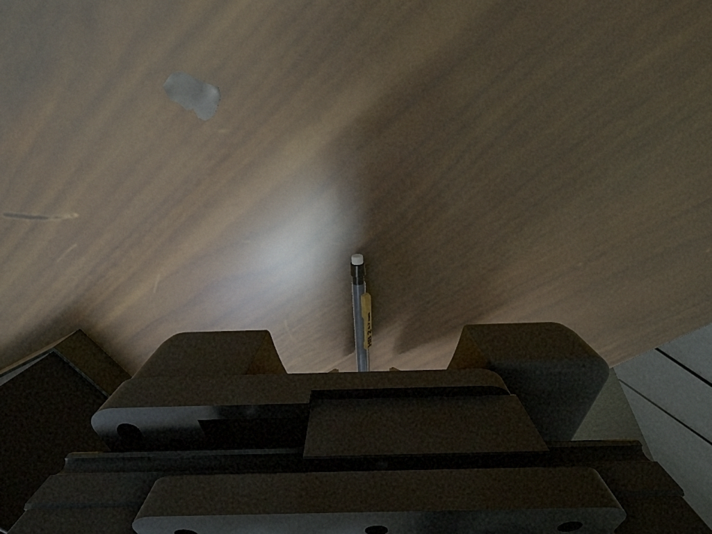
- What depth does the camera see the writing utensil at (356,272) at?
- around 140 millimeters
- Could you estimate how much farther the surface at (706,443) is from the camera than the surface at (296,115)?
- around 828 millimeters
- I need the actual distance from the surface at (160,7) to the writing utensil at (356,272), not the on-screen one.
- around 134 millimeters
